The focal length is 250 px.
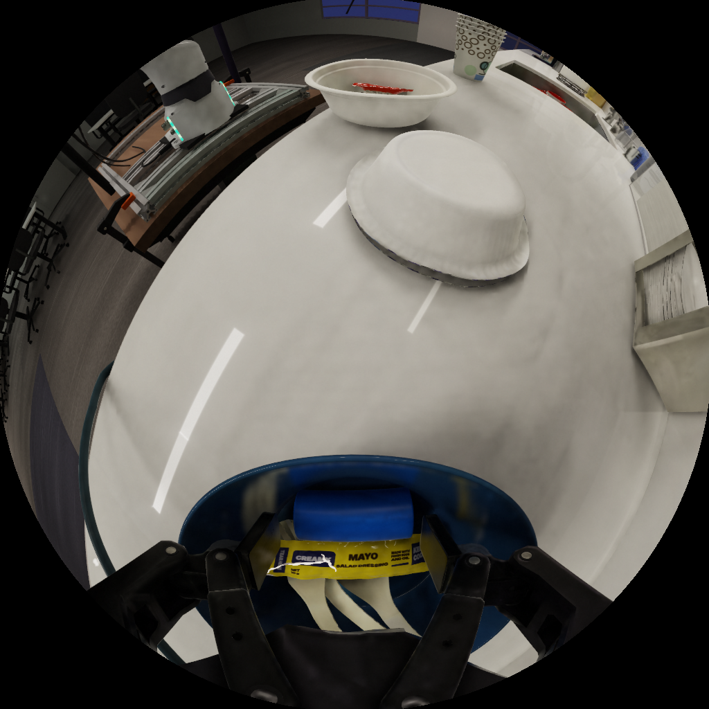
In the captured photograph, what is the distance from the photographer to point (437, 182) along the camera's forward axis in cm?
11.3

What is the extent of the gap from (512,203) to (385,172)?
8.2cm

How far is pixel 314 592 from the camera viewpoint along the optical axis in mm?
92

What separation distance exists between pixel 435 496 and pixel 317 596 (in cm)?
9.0

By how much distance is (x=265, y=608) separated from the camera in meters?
0.090

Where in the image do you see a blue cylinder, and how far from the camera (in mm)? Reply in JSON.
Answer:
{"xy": [383, 515], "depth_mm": 102}

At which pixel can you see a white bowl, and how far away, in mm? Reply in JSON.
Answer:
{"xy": [340, 102], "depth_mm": 140}

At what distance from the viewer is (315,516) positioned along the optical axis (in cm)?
10.2

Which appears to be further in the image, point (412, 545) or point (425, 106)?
point (425, 106)

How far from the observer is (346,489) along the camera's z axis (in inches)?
5.14

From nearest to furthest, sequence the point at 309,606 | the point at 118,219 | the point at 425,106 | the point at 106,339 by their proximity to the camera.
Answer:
the point at 309,606 < the point at 425,106 < the point at 118,219 < the point at 106,339

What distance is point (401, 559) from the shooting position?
10.2 cm

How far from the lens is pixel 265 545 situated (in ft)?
0.256

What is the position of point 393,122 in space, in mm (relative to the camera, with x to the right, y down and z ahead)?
(37, -220, 159)

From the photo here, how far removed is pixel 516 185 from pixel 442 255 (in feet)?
0.286

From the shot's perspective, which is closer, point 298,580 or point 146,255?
point 298,580

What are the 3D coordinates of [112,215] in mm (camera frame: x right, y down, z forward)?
(-516, -296, 280)

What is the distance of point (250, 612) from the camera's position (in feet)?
0.104

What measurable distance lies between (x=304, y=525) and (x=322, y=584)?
0.047m
